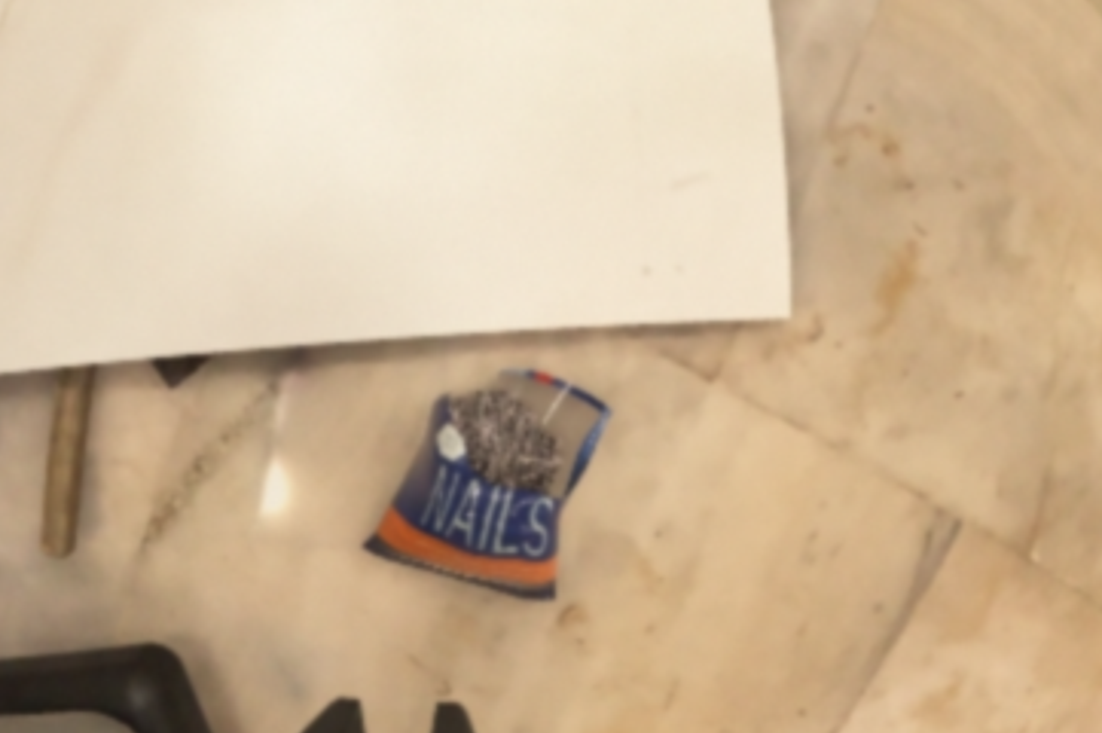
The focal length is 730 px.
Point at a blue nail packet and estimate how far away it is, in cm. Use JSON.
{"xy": [486, 517], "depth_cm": 43.1}
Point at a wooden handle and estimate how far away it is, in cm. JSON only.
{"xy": [65, 508], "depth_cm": 45.6}
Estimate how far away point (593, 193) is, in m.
0.422
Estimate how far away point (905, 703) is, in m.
0.543
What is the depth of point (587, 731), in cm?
52.9
